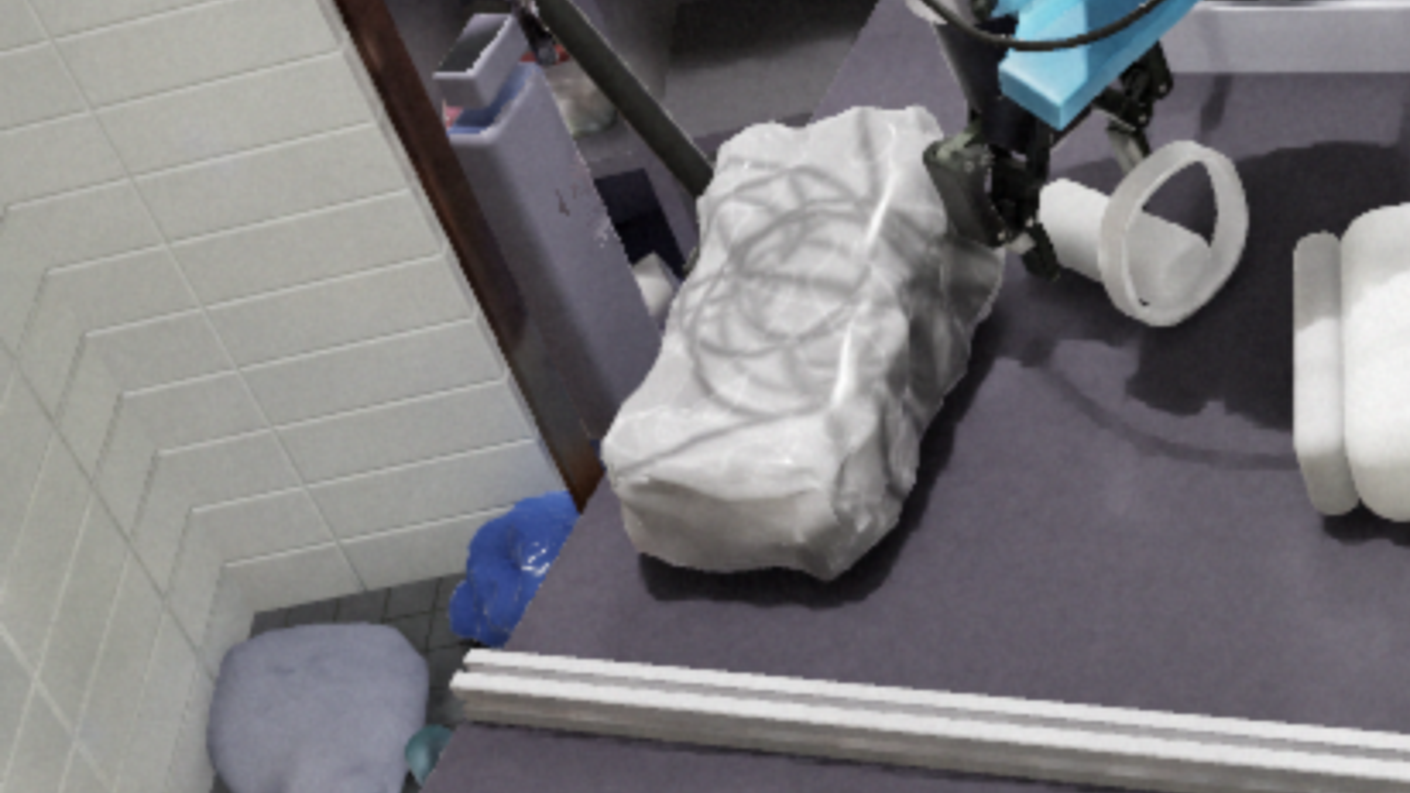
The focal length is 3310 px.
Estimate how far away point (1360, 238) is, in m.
1.588
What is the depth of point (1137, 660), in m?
1.520
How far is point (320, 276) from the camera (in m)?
2.872
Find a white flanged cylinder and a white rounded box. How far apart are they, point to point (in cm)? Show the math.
White flanged cylinder: pixel (1099, 242), depth ≈ 164.2 cm
White rounded box: pixel (1380, 410), depth ≈ 149.5 cm
Offset in the image plane ≈ 14.5 cm
Depth offset = 164.2 − 149.5 = 14.7 cm
Straight-line distance = √(offset in the image plane² + depth offset²) = √(14.5² + 14.7²) = 20.6 cm
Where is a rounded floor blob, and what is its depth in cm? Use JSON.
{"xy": [327, 702], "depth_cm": 295.8}
